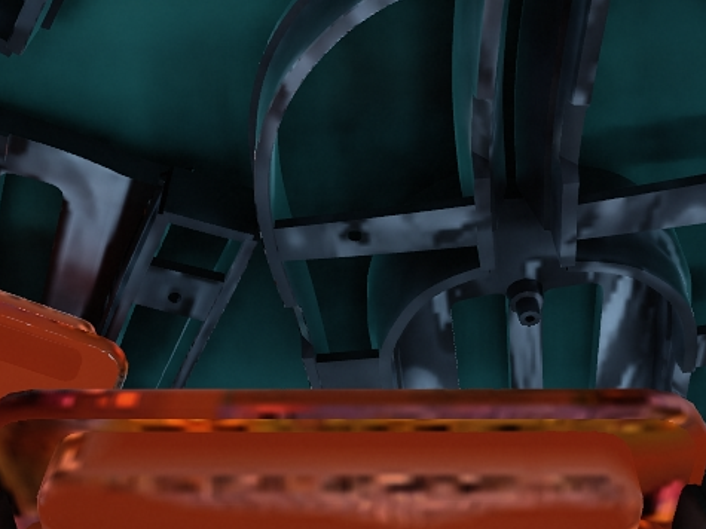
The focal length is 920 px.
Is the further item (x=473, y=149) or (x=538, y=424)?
(x=473, y=149)

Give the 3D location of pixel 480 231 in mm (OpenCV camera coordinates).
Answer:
(22, -6, 156)

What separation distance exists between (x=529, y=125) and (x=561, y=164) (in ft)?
0.047

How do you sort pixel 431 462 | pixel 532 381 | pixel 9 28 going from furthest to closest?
pixel 532 381 → pixel 9 28 → pixel 431 462

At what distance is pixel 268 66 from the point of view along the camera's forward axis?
15.1cm

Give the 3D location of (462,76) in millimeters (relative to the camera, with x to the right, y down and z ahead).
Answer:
(18, -30, 149)

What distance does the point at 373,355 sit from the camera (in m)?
0.183

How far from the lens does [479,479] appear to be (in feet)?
0.258

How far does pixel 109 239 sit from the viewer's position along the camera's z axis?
184mm

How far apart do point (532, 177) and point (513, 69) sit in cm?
2.0

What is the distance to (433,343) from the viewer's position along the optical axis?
206 millimetres

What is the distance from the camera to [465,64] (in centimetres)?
14.7

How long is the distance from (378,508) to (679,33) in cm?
11.9

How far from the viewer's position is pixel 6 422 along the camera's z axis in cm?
8.4

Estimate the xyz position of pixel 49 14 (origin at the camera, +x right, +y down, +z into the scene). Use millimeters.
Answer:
(-49, -40, 150)

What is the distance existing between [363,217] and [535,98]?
36 mm

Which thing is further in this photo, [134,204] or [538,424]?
[134,204]

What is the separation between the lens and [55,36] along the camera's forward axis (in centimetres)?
16.5

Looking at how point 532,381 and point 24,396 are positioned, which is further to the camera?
point 532,381

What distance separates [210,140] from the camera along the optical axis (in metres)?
0.179

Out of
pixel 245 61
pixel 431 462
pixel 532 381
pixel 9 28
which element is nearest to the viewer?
pixel 431 462

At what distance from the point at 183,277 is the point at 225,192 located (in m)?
0.018
